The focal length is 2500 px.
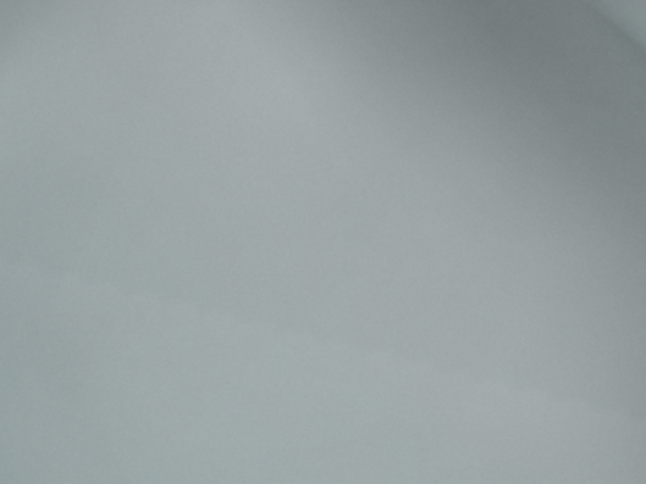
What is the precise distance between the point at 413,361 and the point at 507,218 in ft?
0.140

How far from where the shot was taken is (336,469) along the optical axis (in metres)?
0.458

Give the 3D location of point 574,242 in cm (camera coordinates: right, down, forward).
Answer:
(5.1, 0.0, 50.5)

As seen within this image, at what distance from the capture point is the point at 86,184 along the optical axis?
18.50 inches

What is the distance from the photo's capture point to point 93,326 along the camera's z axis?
45.5 cm

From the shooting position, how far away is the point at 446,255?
492 millimetres

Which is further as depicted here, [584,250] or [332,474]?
[584,250]

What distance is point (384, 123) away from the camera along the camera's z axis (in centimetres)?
50.3

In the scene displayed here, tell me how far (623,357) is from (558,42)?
0.248 feet

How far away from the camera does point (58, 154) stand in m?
0.471

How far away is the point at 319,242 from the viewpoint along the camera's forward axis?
0.483 meters

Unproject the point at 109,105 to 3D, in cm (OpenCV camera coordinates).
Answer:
(-4.1, -2.6, 48.1)

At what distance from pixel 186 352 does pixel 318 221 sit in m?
0.043

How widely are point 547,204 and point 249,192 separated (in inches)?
2.55

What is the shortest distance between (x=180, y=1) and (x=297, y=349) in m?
0.079

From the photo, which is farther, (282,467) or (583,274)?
(583,274)

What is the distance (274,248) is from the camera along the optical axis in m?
0.478

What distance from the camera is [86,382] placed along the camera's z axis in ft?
1.471

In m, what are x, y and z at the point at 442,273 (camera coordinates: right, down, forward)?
(0.023, 0.006, 0.489)

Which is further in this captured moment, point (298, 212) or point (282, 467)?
point (298, 212)
